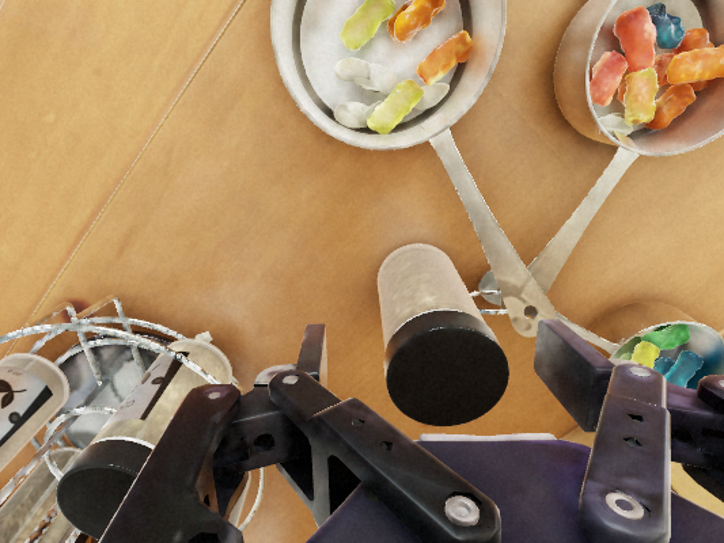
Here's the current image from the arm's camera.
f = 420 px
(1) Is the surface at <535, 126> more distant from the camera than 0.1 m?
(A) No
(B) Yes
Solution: (B) Yes
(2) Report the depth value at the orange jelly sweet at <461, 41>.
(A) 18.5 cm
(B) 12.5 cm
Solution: (A) 18.5 cm
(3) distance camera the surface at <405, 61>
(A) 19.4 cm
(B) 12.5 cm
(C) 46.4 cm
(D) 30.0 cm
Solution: (A) 19.4 cm
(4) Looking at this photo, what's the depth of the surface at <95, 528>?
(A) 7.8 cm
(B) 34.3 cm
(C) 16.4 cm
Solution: (C) 16.4 cm
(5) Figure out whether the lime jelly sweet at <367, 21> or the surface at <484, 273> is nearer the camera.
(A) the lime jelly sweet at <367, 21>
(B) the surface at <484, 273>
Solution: (A) the lime jelly sweet at <367, 21>
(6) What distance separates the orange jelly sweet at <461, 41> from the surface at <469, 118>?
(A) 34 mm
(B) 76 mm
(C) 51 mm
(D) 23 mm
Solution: (A) 34 mm
